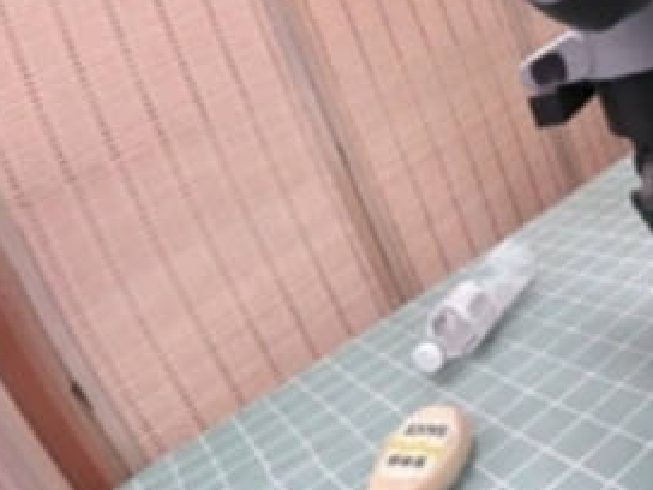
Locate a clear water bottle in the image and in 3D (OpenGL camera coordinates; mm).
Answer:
(507, 265), at (211, -24, -738)

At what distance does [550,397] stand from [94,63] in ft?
2.13

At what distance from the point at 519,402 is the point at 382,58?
60.6 centimetres

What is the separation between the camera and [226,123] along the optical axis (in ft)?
2.82

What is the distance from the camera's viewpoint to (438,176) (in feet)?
3.44

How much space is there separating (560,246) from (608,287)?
0.525 ft

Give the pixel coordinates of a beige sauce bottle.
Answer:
(409, 471)

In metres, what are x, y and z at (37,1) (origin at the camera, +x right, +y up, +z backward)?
(-0.366, 0.294, -0.718)

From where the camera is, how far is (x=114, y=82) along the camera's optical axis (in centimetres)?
77.7

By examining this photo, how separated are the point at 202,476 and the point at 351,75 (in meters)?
0.60

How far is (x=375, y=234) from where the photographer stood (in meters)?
0.99

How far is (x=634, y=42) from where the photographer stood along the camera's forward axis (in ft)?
1.26

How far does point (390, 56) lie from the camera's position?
3.251 feet

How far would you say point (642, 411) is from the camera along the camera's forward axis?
481 mm

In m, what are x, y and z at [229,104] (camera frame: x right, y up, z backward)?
(-0.134, 0.187, -0.860)

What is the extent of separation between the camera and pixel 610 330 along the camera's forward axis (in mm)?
609
